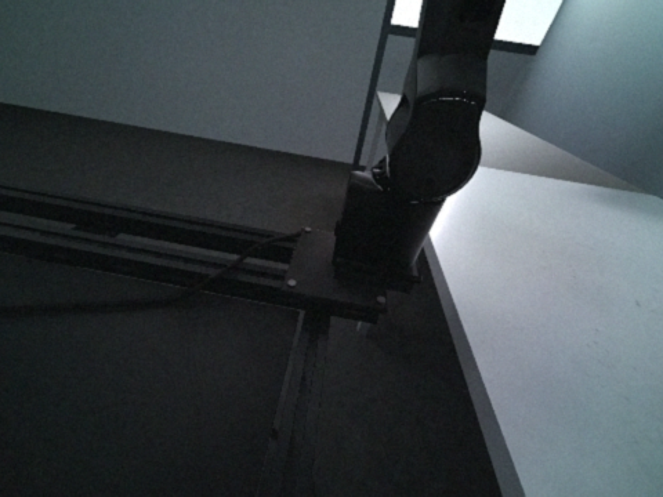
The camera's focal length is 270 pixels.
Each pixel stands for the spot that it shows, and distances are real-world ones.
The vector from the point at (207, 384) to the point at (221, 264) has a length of 12.7 cm.
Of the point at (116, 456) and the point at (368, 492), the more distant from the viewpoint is the point at (368, 492).
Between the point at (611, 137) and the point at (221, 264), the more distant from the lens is the point at (611, 137).
